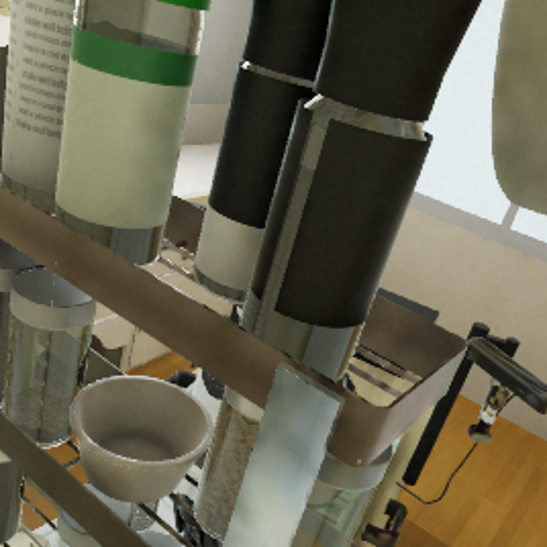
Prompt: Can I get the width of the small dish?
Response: The width of the small dish is 73 millimeters.

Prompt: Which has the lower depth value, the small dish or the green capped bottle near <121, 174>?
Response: Depth-wise, of the small dish and the green capped bottle near <121, 174>, the nearer is the green capped bottle.

